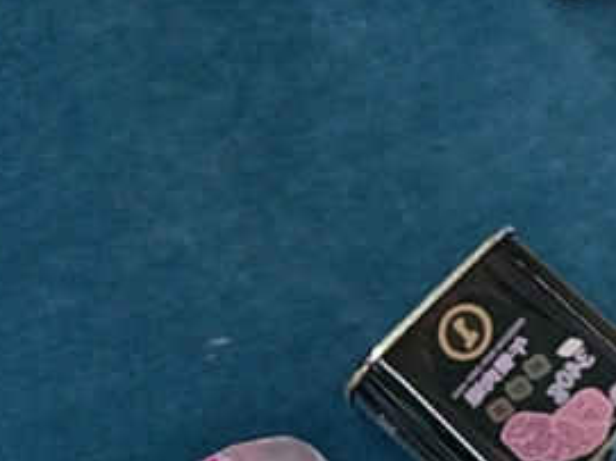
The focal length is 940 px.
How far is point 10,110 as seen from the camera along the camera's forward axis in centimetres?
46.5

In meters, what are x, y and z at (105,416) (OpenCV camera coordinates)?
(-0.085, 0.079, 0.403)

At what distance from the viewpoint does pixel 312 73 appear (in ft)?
1.519

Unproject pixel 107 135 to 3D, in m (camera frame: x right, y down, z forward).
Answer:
(-0.091, -0.043, 0.457)

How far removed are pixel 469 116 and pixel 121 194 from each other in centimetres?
16.5

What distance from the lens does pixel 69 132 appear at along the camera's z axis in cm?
45.8

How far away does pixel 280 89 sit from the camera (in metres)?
0.461

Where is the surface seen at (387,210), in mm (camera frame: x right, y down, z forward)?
(37, -9, 432)

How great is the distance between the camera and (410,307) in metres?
0.413

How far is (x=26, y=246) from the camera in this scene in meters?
0.437

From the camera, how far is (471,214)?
42.8cm

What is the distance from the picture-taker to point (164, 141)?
45.3 centimetres

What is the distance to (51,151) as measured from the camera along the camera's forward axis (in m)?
0.455

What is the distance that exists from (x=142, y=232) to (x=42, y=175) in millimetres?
55

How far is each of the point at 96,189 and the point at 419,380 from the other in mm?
183
